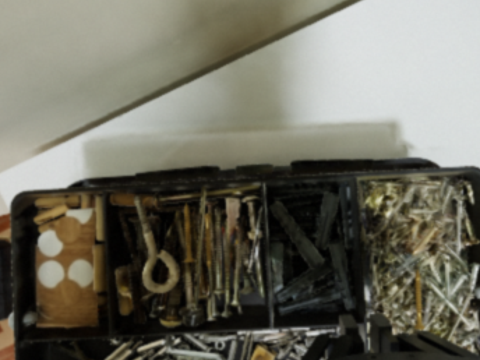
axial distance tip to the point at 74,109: 18.9 cm.
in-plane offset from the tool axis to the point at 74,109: Left 26.2 cm, up 15.8 cm.
